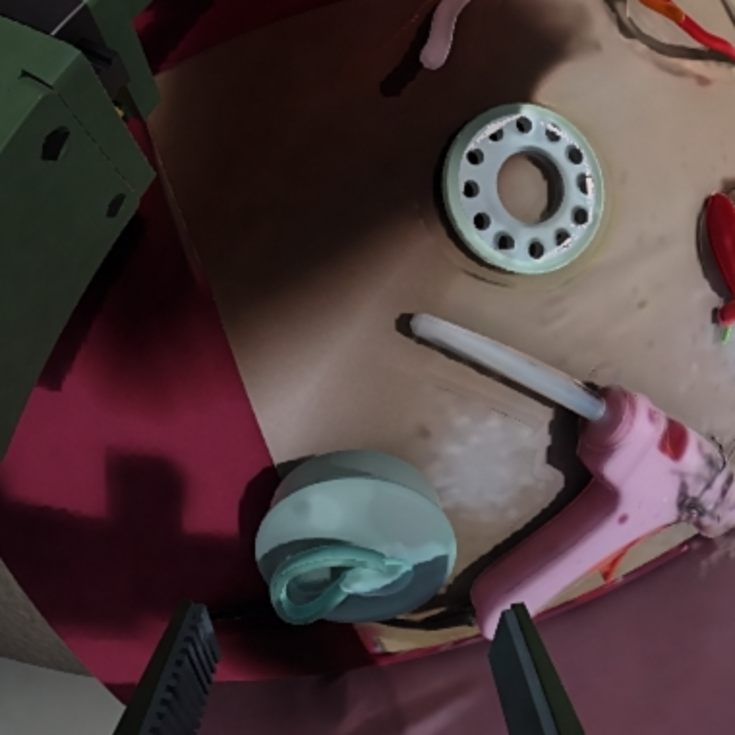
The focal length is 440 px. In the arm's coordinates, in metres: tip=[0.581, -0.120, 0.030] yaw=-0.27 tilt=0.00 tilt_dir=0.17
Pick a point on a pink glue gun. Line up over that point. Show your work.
Pink glue gun: pixel (631, 480)
Spot straight below the gripper: (352, 590)
Gap right in the picture ≈ 0.091 m
Gap up in the picture ≈ 0.029 m
Picture right, in the arm's axes = (cos(yaw), sin(yaw)) = (cos(-0.27), sin(-0.27)) = (0.964, -0.267)
Picture up, in the arm's axes = (-sin(yaw), cos(yaw)) = (0.267, 0.964)
Move = gap right × picture right + gap up × picture up = 0.091 × (0.964, -0.267) + 0.029 × (0.267, 0.964) = (0.095, 0.004) m
Goal = tip + move = (0.581, -0.120) + (0.095, 0.004) = (0.676, -0.116) m
Distance to move = √(0.095² + 0.004²) = 0.095 m
Already lined up (within 0.02 m)? 0.095 ≥ 0.02, so no
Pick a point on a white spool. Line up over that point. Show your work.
White spool: pixel (569, 190)
Spot straight below the gripper: (352, 590)
Gap right in the picture ≈ 0.065 m
Gap up in the picture ≈ 0.120 m
Picture right, in the arm's axes = (cos(yaw), sin(yaw)) = (cos(-0.27), sin(-0.27)) = (0.964, -0.267)
Picture up, in the arm's axes = (-sin(yaw), cos(yaw)) = (0.267, 0.964)
Move = gap right × picture right + gap up × picture up = 0.065 × (0.964, -0.267) + 0.120 × (0.267, 0.964) = (0.095, 0.098) m
Goal = tip + move = (0.581, -0.120) + (0.095, 0.098) = (0.676, -0.022) m
Distance to move = √(0.095² + 0.098²) = 0.136 m
Already lined up (within 0.02 m)? 0.136 ≥ 0.02, so no
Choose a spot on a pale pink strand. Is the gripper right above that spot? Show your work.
Pale pink strand: pixel (440, 41)
Spot straight below the gripper: (352, 590)
Gap right in the picture ≈ 0.023 m
Gap up in the picture ≈ 0.158 m
Picture right, in the arm's axes = (cos(yaw), sin(yaw)) = (cos(-0.27), sin(-0.27)) = (0.964, -0.267)
Picture up, in the arm's axes = (-sin(yaw), cos(yaw)) = (0.267, 0.964)
Move = gap right × picture right + gap up × picture up = 0.023 × (0.964, -0.267) + 0.158 × (0.267, 0.964) = (0.064, 0.146) m
Goal = tip + move = (0.581, -0.120) + (0.064, 0.146) = (0.645, 0.026) m
Distance to move = √(0.064² + 0.146²) = 0.159 m
Lined up (within 0.02 m)? 0.159 ≥ 0.02, so no
